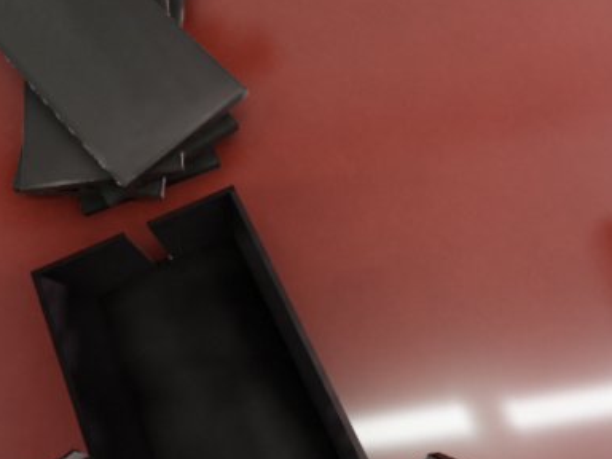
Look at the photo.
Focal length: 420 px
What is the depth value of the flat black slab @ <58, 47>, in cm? Around 22 cm.
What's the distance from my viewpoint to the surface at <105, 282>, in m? Around 0.21 m.
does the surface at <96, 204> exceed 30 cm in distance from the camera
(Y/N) N.
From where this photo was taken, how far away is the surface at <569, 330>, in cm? Around 26 cm.
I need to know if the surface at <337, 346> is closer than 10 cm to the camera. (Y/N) N.
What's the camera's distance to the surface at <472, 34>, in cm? Around 32 cm.
